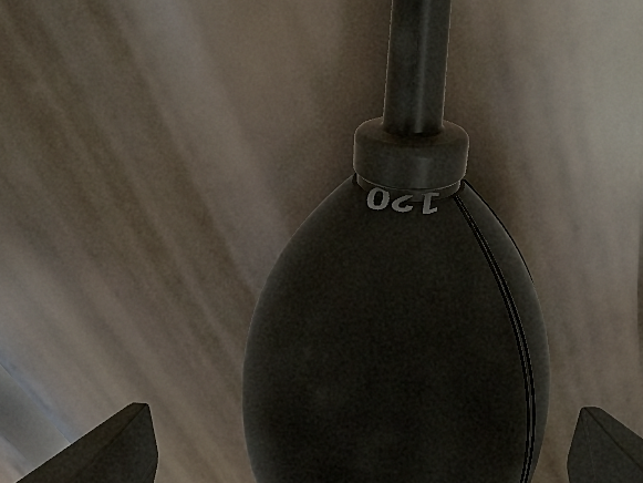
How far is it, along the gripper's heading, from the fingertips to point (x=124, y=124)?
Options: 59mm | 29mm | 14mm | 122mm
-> 29mm
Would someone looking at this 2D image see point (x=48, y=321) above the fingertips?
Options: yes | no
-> yes
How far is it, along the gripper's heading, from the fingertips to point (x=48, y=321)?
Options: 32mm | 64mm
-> 32mm
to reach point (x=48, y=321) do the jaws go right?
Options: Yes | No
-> No
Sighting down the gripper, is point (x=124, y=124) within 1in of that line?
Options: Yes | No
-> No
